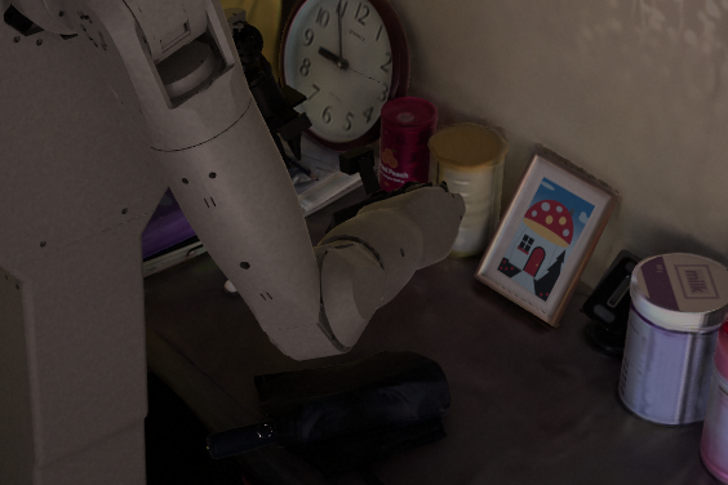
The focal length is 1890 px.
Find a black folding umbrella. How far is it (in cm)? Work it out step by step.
Location: (362, 405)
Opposite edges: (209, 451), (450, 404)
Size in the image = sqrt((450 - 209)**2 + (451 - 404)**2) = 246 px
Actual size ~ 31.0 cm
Depth = focal length * actual size / size in the image = 1890 * 31.0 / 246 = 238.2 cm
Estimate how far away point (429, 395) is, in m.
2.36
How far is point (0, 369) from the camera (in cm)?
216.9
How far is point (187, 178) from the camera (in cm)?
183.6
